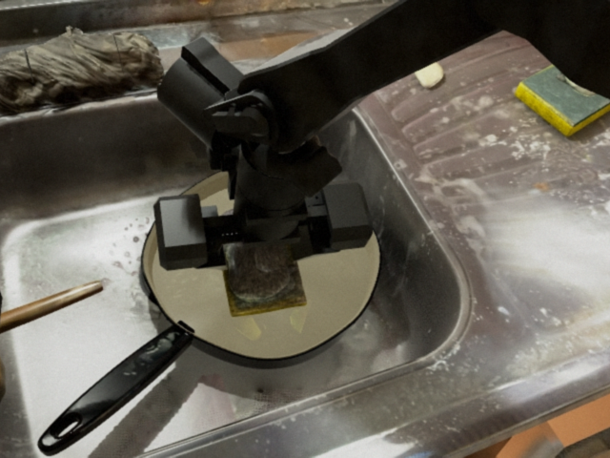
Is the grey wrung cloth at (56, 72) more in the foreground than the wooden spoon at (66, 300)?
No
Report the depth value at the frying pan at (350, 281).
64.9 cm
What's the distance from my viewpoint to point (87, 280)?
64.2 cm
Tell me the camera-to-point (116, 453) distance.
54.0 cm
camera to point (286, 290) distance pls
62.7 cm
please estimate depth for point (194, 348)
61.3 cm
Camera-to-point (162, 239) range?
54.3 cm
